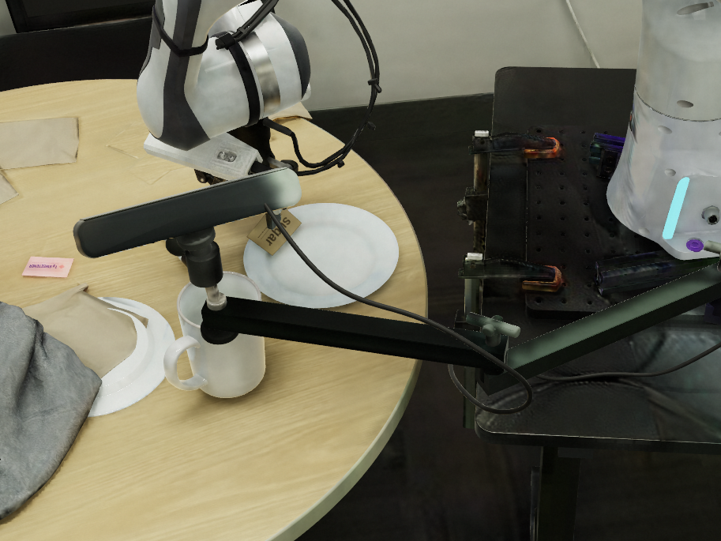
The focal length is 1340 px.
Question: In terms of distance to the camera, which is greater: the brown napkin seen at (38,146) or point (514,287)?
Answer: The brown napkin seen at (38,146).

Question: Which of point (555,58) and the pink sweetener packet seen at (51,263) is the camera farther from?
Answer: Point (555,58).

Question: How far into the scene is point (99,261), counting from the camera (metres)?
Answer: Around 1.66 metres.

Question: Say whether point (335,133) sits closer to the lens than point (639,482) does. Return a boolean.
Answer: False

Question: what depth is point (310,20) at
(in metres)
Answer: Around 2.76 metres.

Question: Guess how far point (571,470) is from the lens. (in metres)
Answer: Around 1.65 metres.

